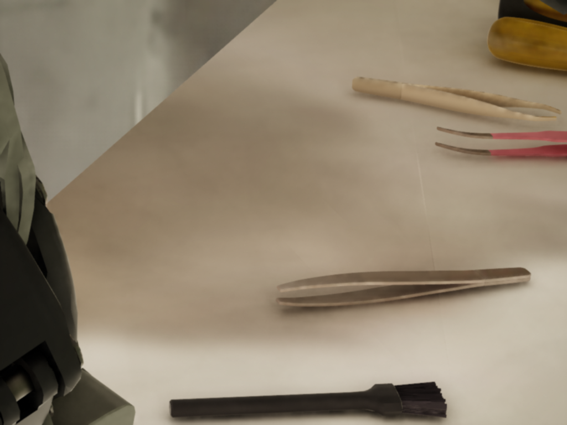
How far is pixel (563, 122) from where the picture was taken? I need it in millimeters. 839
How far is the pink tweezers seen at (532, 151) from where the picture was taken? I need it in millimeters. 799
How far is pixel (289, 52) from where the picture was taken? I need it in millimeters. 906
